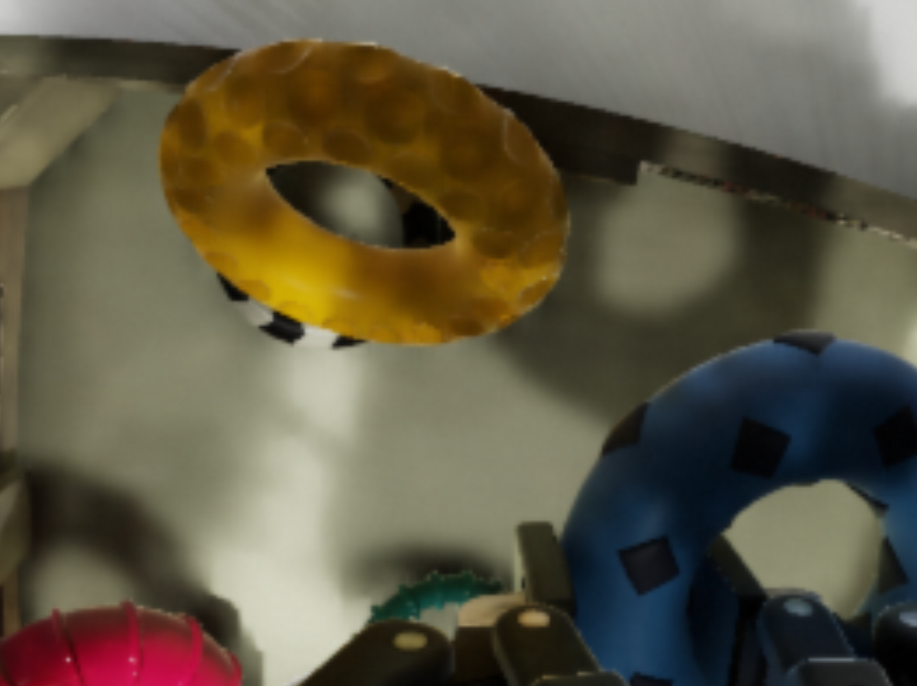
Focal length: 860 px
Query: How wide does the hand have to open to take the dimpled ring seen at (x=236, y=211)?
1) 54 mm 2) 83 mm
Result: 2
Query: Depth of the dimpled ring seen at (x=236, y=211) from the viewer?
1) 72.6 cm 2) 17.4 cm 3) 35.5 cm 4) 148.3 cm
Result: 2
